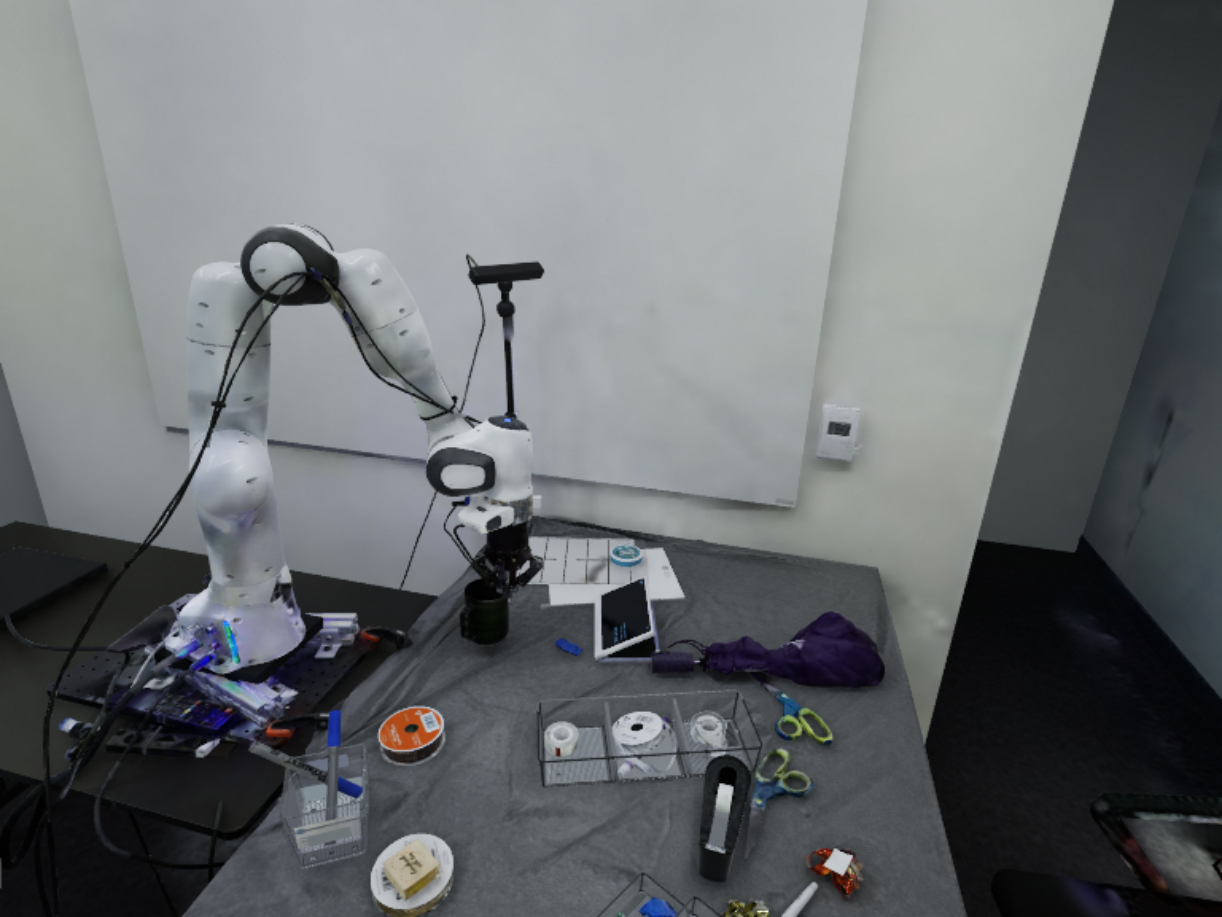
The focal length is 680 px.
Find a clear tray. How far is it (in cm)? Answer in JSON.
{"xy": [661, 763], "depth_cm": 100.3}
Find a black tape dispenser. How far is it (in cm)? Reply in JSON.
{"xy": [726, 825], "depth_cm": 88.6}
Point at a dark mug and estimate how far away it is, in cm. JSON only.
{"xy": [479, 615], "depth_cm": 123.4}
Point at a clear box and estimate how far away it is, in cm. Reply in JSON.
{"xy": [307, 847], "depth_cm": 85.1}
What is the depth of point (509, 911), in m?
0.83
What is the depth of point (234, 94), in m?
1.61
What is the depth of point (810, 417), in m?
1.55
